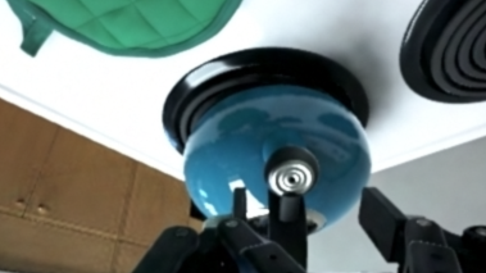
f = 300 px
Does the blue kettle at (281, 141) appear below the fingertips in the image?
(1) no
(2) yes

1

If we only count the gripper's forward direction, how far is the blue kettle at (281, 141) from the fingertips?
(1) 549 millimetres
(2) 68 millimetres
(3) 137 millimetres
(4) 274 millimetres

2

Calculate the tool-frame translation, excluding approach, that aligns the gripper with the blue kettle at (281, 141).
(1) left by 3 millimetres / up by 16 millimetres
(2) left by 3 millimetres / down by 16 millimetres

1

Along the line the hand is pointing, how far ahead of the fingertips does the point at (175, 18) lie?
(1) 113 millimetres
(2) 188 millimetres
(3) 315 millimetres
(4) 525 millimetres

1

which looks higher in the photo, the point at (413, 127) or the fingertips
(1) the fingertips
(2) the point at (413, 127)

2

